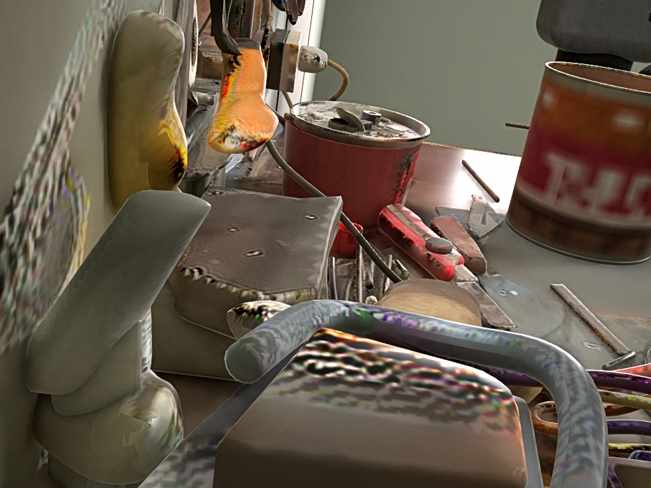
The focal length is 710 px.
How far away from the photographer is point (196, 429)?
0.26 metres

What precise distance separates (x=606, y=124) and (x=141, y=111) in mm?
431

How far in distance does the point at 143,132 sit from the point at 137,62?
37 mm

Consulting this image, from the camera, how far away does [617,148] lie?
0.62 metres

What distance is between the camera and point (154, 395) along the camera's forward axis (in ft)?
0.95

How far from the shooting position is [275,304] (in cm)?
34.8

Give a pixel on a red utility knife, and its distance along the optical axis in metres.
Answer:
(403,223), 0.621 metres

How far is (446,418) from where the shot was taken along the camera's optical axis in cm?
23.6

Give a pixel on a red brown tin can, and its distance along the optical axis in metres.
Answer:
(565, 187), 0.653 metres

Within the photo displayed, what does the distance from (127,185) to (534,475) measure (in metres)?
0.24

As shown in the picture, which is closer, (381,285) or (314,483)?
(314,483)

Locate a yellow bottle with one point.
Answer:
(145, 69)

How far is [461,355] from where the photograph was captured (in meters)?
0.33

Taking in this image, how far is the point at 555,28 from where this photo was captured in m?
1.19

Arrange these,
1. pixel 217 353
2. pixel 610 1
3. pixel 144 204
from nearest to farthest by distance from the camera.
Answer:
pixel 144 204 → pixel 217 353 → pixel 610 1

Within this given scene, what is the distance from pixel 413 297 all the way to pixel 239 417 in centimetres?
20.0

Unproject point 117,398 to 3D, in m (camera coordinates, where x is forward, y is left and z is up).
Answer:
(0.294, 0.085, -0.063)

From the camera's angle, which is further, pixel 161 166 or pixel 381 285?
pixel 381 285

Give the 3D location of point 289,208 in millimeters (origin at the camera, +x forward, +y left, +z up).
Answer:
(482, 25, 24)

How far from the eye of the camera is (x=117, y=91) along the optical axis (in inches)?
13.55
